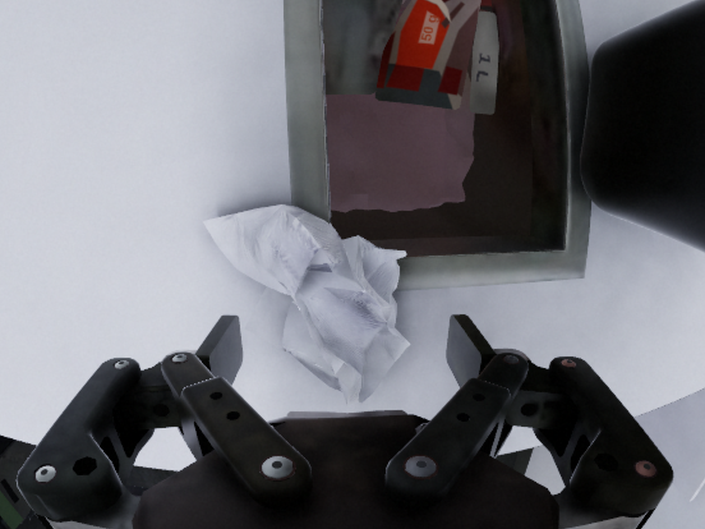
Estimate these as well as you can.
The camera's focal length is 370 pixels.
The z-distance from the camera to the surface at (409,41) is 13 inches.
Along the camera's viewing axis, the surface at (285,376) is 8 inches out.
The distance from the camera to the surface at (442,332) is 8 inches.
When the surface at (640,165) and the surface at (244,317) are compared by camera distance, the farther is the surface at (244,317).
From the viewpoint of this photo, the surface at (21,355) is 7 inches away.
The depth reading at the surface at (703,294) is 8 inches.
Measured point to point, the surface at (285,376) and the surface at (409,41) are 13 inches apart.
